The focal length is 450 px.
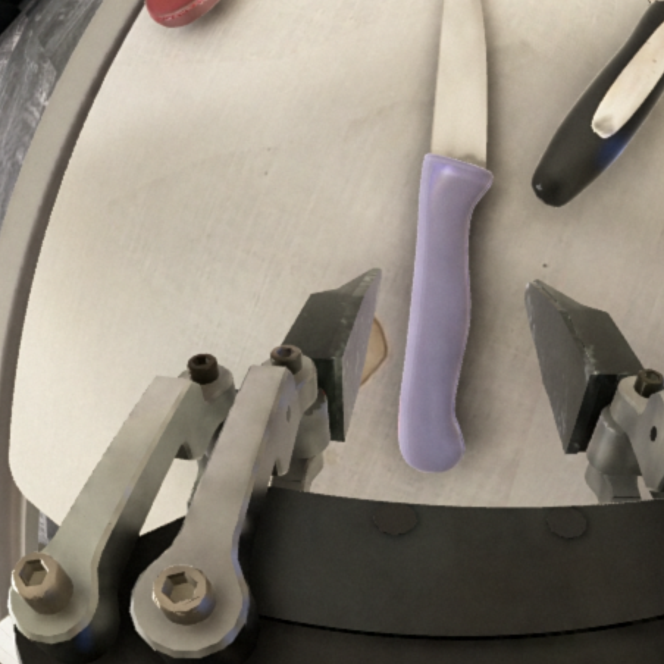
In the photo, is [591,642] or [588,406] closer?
[591,642]

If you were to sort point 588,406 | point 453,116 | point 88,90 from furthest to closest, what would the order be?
point 88,90
point 453,116
point 588,406

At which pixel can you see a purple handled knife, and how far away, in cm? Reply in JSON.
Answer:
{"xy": [422, 407], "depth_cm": 15.4}

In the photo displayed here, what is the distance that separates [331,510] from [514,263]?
13.9cm

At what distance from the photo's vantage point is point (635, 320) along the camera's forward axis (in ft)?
0.497

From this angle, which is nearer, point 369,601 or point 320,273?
point 369,601

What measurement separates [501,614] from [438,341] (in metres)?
0.120

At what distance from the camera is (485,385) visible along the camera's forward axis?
0.167m

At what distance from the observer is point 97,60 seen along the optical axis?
198mm

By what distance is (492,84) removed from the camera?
0.496ft

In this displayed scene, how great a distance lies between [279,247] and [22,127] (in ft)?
1.103

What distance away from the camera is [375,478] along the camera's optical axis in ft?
0.596

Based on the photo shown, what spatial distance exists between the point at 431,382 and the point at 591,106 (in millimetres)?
110

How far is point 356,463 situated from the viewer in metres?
0.182

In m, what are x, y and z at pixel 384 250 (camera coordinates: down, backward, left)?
(-0.031, -0.169, -0.020)

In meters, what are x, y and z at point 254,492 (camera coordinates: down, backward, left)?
(0.017, -0.045, 0.008)

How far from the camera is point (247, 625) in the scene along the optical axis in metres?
0.032

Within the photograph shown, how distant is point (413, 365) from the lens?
0.506 feet
